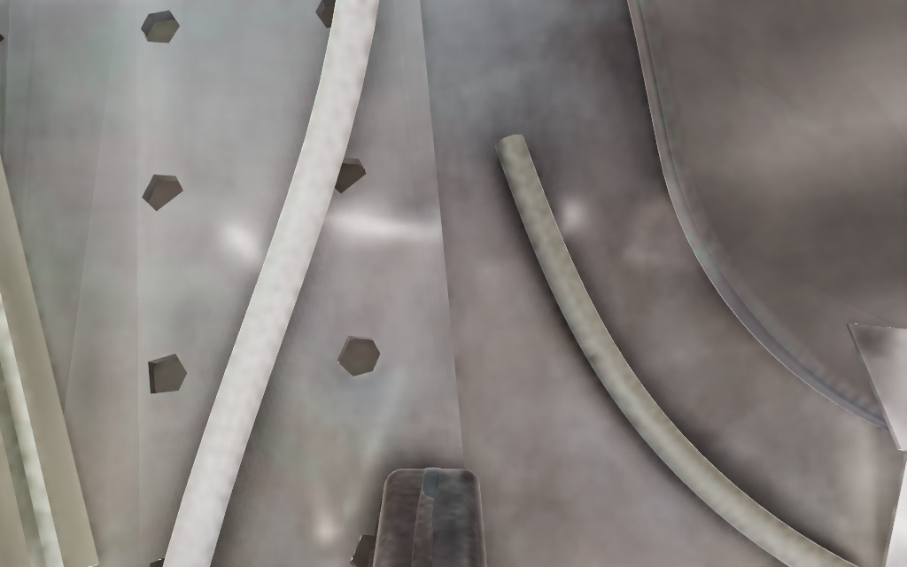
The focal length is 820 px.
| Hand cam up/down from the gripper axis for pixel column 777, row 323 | Up. |
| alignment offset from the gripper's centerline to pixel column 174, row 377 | 3.5 cm to the left, 1.3 cm up. |
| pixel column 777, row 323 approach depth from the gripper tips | 2.3 cm. |
